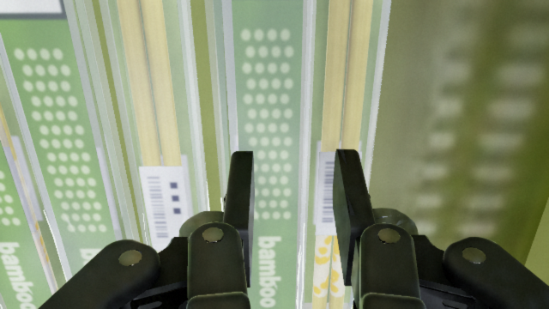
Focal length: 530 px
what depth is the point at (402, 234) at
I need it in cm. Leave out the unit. 12.4
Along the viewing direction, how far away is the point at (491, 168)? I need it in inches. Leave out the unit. 7.7
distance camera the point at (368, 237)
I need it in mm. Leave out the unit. 124
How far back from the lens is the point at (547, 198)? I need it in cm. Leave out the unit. 20.3
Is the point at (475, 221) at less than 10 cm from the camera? no
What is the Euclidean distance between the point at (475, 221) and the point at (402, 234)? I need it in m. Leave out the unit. 0.098
